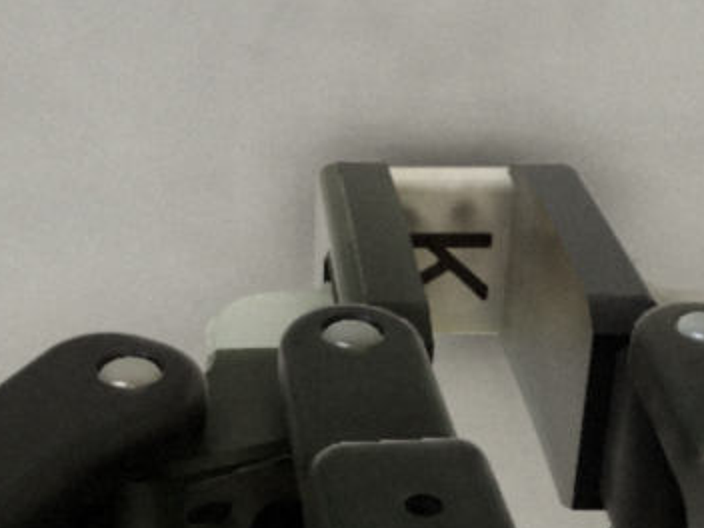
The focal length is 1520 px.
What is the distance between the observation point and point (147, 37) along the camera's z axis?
0.557 feet

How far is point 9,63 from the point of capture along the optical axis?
16.9cm

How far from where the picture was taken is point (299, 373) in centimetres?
12.0

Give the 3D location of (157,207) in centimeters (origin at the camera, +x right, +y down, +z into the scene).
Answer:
(-2.3, -0.7, 17.9)

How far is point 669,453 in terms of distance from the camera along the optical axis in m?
0.119

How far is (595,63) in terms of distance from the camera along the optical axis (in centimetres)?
17.7

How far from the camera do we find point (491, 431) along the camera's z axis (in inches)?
7.78

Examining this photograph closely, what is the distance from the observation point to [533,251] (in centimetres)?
16.1

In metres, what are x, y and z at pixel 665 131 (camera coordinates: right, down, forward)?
(0.037, -0.016, 0.182)

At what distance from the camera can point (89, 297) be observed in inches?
7.22

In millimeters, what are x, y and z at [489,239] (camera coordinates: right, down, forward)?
(15, -3, 171)

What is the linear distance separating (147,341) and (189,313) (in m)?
0.063

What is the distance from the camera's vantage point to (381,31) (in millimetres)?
172
